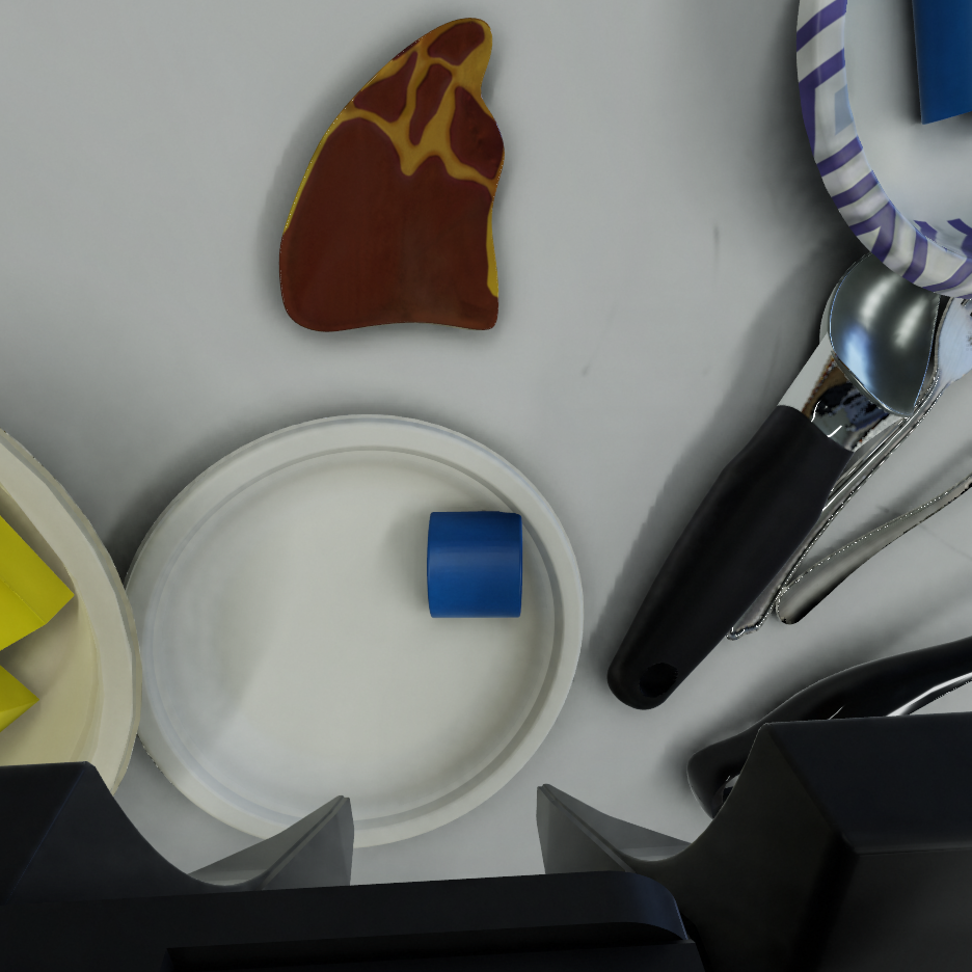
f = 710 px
- fingertip plane to the brown toy steak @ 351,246: 104 mm
- fingertip plane to the ice cream scoop: 96 mm
- fingertip plane to the blue block @ 475,549: 79 mm
- fingertip plane to the surface at 546,106: 134 mm
- fingertip plane to the surface at 597,514: 109 mm
